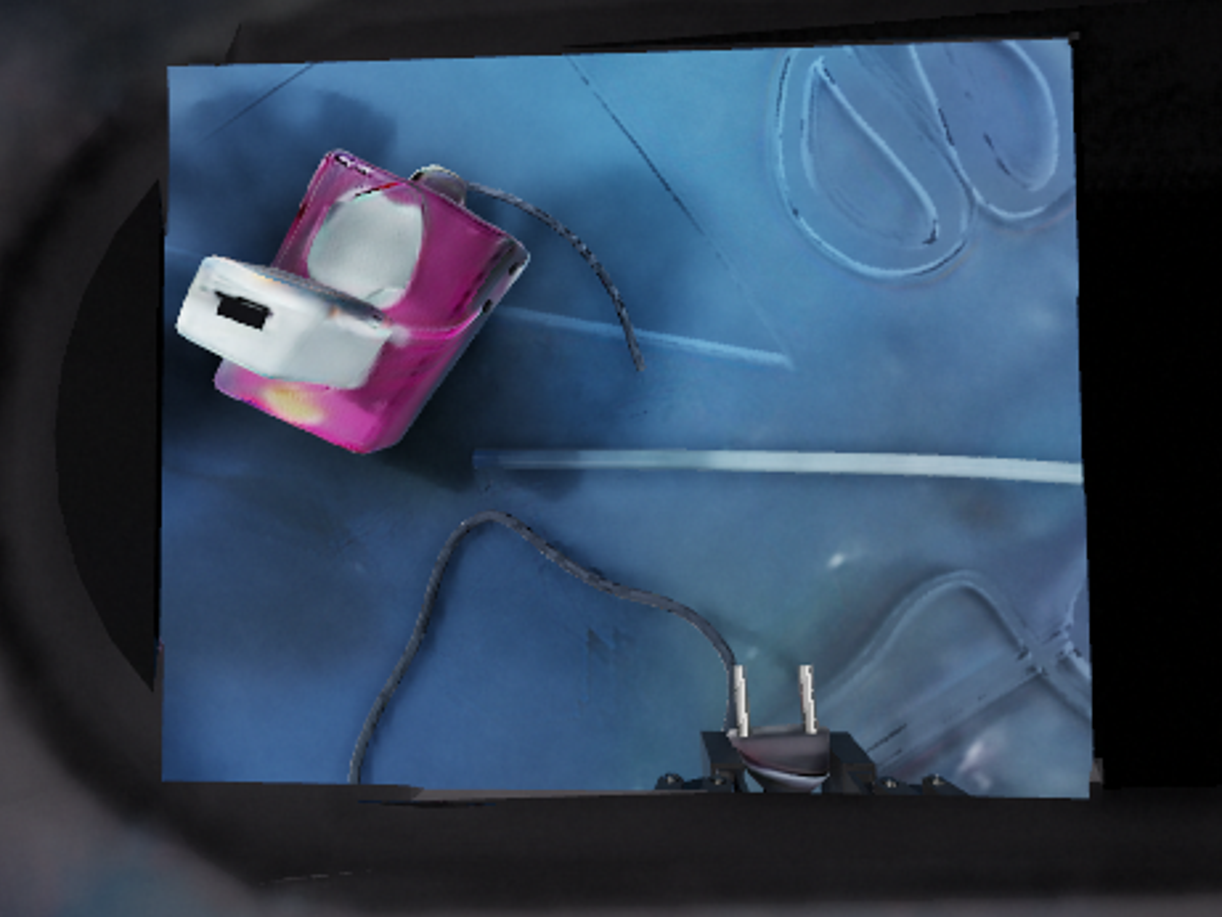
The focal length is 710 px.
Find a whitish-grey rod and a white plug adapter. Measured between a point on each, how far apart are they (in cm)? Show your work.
Whitish-grey rod: pixel (1003, 473), depth ≈ 25.0 cm
White plug adapter: pixel (303, 335), depth ≈ 19.1 cm
Offset across the image ≈ 23.0 cm
Depth offset = 25.0 - 19.1 = 5.9 cm
Total distance = sqrt(offset across the image^2 + depth offset^2) = sqrt(23.0^2 + 5.9^2) = 23.7 cm
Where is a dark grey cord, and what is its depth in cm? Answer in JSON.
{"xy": [534, 539], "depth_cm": 25.8}
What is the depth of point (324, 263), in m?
0.25
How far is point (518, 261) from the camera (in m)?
0.26
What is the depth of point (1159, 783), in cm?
1.5
